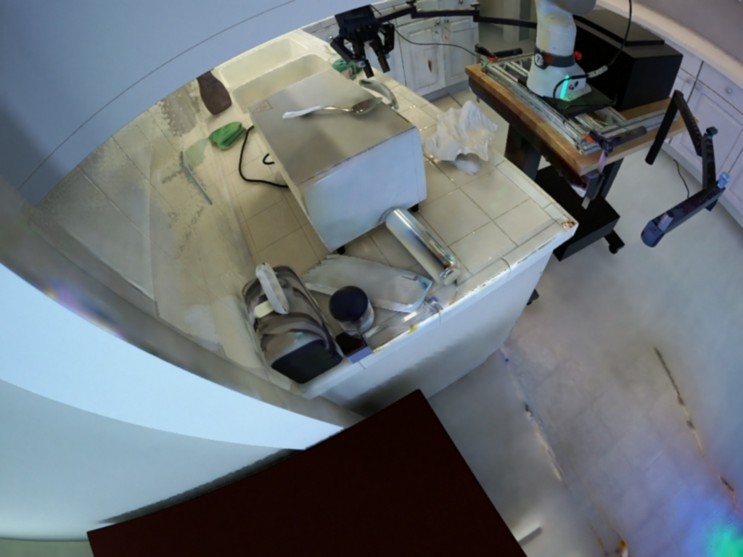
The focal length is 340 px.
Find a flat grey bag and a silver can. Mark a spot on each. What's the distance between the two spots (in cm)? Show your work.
Flat grey bag: pixel (374, 279), depth ≈ 58.2 cm
Silver can: pixel (447, 267), depth ≈ 54.3 cm
Gap across the image ≈ 12.0 cm
Depth gap = 58.2 - 54.3 = 3.9 cm
Distance = sqrt(gap across the image^2 + depth gap^2) = sqrt(12.0^2 + 3.9^2) = 12.6 cm
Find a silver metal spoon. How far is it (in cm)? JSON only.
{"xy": [363, 105], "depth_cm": 55.6}
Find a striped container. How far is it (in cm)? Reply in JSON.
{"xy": [305, 347], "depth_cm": 45.3}
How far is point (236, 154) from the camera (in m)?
0.915
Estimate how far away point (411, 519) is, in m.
0.580
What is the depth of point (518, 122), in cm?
92.7
